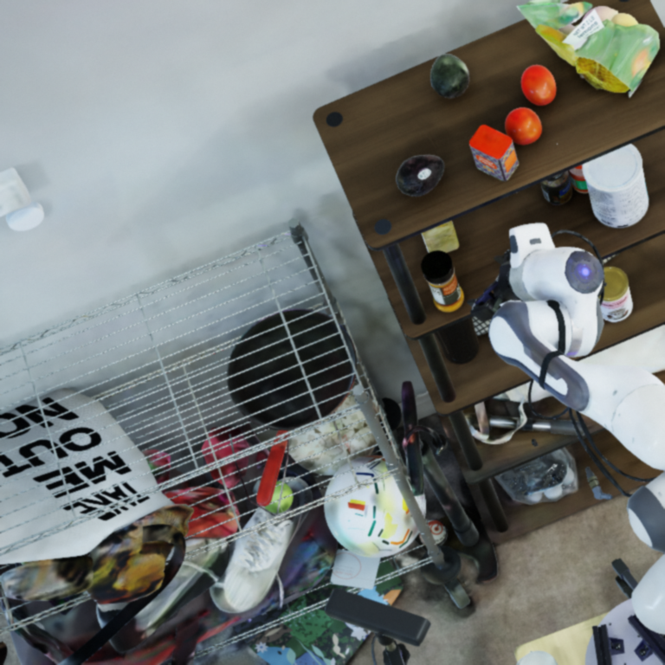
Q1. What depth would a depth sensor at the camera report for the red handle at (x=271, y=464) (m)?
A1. 4.86

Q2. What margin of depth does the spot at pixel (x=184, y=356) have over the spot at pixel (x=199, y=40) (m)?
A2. 0.83

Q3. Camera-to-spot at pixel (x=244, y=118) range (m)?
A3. 4.52

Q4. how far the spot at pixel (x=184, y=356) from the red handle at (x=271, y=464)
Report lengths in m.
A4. 0.38

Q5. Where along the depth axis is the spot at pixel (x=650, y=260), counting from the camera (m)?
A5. 4.89

